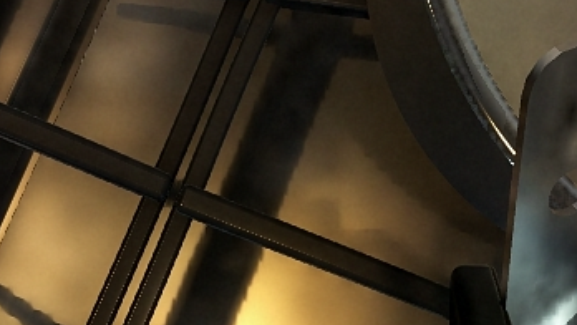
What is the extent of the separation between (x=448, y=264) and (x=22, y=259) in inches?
6.57

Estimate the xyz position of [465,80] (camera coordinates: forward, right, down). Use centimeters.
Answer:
(23.0, 4.2, -2.0)

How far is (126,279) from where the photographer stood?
12.32 inches

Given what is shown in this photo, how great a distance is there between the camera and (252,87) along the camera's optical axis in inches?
15.59

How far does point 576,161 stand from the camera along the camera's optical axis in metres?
0.136

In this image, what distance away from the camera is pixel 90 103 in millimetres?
386

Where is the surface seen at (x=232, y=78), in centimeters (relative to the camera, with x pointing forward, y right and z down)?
(32.5, -1.8, -2.8)

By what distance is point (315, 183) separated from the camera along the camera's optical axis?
0.395 meters

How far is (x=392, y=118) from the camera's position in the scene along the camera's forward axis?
1.323 feet

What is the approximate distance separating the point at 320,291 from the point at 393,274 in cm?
7.6

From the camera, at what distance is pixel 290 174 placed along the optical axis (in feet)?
1.294

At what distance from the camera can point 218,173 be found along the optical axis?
0.390 meters

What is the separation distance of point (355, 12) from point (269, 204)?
0.097m

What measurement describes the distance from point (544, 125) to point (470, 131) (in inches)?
5.36

